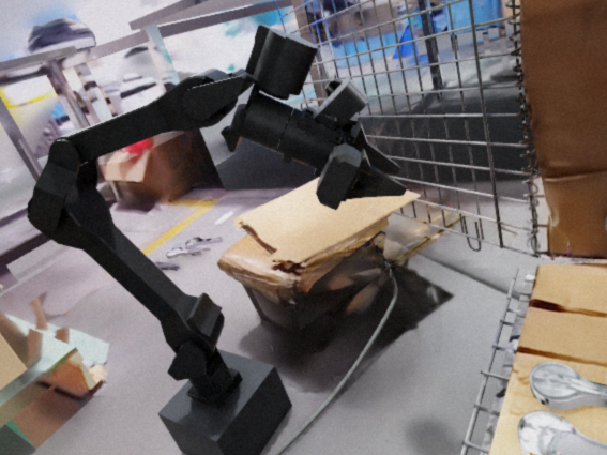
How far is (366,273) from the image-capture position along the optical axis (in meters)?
0.956

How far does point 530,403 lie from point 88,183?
2.031 feet

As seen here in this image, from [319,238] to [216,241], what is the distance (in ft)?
2.441

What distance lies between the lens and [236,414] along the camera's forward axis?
0.660m

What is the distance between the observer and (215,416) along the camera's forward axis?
669mm

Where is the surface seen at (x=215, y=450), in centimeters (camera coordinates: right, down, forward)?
(-12.4, 32.1, 65.1)

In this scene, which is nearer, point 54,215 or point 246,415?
point 54,215

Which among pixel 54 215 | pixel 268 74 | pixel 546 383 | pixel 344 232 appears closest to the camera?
pixel 268 74

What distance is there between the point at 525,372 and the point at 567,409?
2.44 inches

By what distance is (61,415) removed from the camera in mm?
913

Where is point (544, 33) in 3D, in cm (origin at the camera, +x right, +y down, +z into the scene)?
(33.7, -27.1, 54.1)

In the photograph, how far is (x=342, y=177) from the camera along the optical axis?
418mm

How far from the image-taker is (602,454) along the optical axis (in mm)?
405

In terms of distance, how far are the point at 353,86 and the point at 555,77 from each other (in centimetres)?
33.1

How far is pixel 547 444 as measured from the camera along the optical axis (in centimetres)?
42.7

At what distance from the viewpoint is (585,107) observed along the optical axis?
1.836 feet

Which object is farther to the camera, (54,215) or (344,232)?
(344,232)

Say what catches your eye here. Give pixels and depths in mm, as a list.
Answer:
- brown cardboard carton (281, 262): 793 mm
- spoon-shaped metal rod (563, 388): 474 mm
